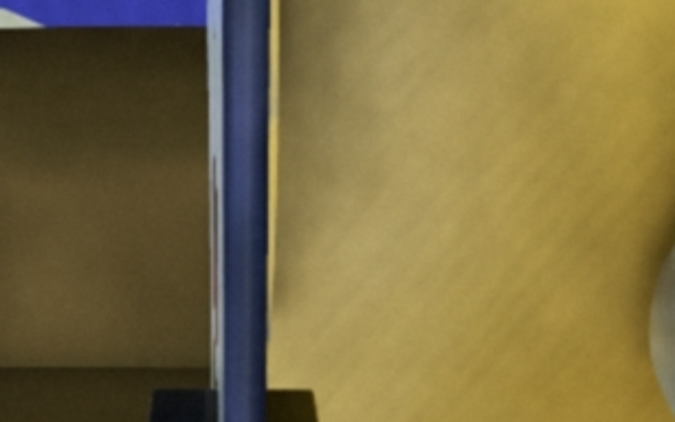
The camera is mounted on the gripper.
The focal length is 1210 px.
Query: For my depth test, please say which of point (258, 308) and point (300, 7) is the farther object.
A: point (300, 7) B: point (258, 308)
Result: A
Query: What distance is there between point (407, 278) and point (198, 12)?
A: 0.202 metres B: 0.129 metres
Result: A
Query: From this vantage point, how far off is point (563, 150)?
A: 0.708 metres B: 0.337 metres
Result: B
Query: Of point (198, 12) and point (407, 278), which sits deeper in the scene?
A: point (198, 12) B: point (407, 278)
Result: B
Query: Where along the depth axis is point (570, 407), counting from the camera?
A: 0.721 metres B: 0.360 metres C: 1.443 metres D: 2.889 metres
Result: B
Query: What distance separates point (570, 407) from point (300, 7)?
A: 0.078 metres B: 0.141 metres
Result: B
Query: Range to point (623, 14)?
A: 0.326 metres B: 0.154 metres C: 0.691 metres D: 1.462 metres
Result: A
